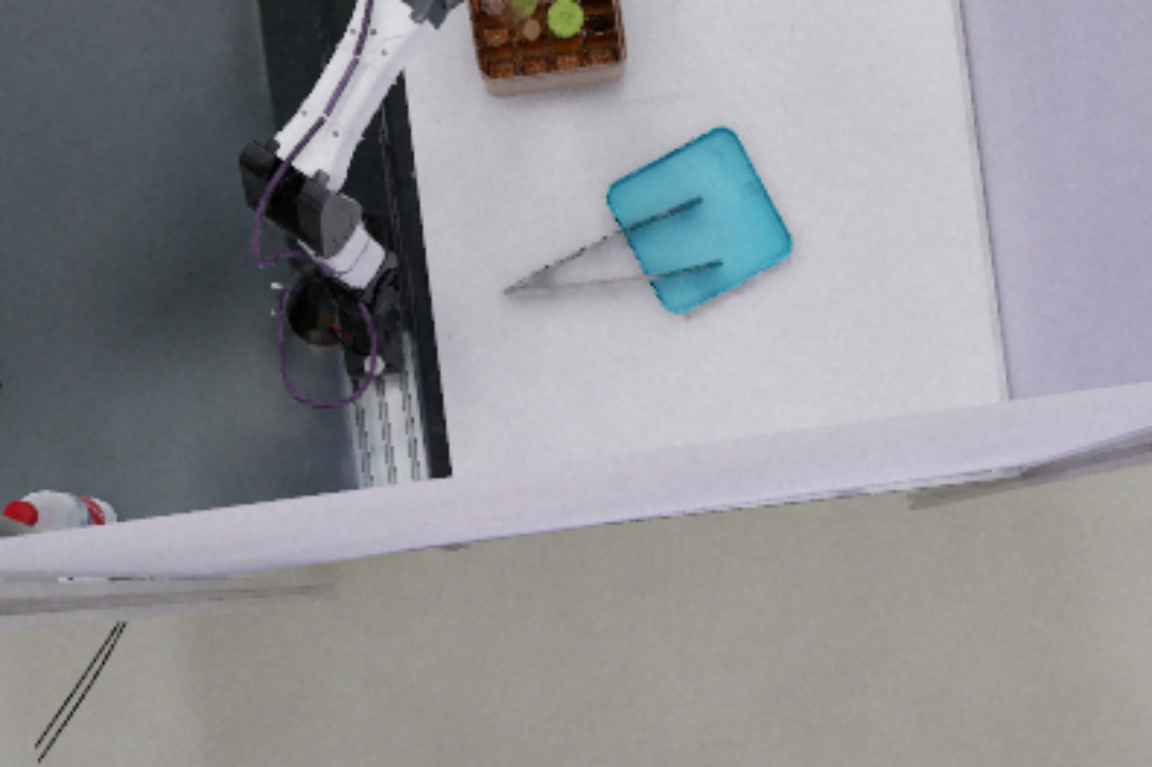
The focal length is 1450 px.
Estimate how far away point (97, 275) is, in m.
1.80
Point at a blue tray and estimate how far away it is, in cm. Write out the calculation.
Position in the image: (748, 220)
Edge pixels: (664, 154), (734, 285)
Span in pixels = sqrt((734 - 664)**2 + (285 - 154)**2) = 149 px
Real span ~ 18.8 cm
Distance from the camera = focal length * real span / span in pixels = 1450 * 18.8 / 149 = 183.0 cm
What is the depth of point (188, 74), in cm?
180.7
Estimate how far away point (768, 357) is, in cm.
183.1
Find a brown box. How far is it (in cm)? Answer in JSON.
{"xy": [535, 83], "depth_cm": 178.7}
